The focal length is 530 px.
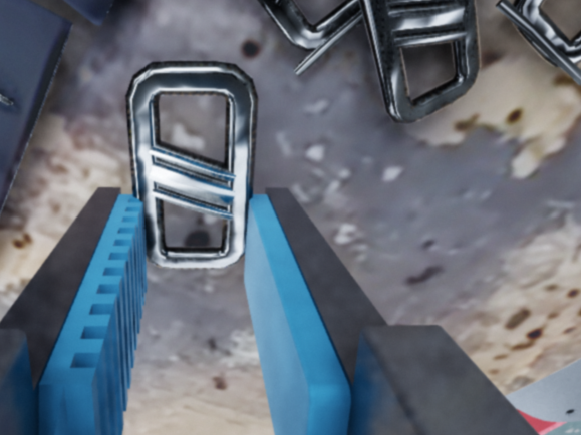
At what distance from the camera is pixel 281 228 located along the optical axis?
0.231ft

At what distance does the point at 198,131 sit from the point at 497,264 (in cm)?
7.5

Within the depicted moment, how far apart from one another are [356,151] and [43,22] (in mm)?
61

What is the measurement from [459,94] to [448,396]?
0.251 feet

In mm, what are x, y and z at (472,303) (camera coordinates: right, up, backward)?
(43, -21, -135)

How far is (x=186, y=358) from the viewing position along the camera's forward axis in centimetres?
13.6

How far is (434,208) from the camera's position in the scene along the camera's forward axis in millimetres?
118

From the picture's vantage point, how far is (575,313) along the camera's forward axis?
5.52 inches

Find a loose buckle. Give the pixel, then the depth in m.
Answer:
(407, 20), 0.086 m

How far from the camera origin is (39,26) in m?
0.08

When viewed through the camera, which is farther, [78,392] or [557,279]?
[557,279]

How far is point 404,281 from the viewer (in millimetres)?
129

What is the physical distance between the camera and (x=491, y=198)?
11.8cm

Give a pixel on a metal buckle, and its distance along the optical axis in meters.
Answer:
(226,183), 0.079 meters

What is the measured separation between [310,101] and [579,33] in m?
0.04

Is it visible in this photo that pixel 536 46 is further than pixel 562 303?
No

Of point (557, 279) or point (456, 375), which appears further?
point (557, 279)

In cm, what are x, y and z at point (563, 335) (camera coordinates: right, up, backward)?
(6.7, -3.0, -14.4)

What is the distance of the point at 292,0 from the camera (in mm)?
86
